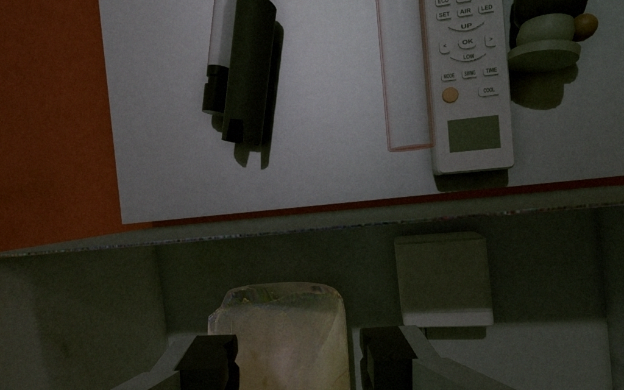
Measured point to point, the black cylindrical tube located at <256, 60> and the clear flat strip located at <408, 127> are 10.2cm apart.
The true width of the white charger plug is 5.5cm.
